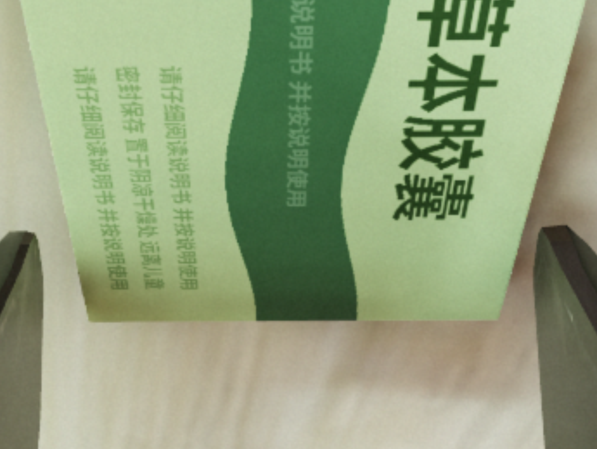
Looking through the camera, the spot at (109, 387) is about 24 centimetres away.
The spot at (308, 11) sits 14 centimetres from the camera.
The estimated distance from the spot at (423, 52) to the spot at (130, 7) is 4 centimetres.
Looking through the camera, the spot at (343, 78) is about 15 centimetres away.
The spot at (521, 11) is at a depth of 14 centimetres.
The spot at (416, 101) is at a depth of 15 centimetres.
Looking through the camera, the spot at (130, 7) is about 14 centimetres away.
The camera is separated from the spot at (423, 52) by 14 centimetres.
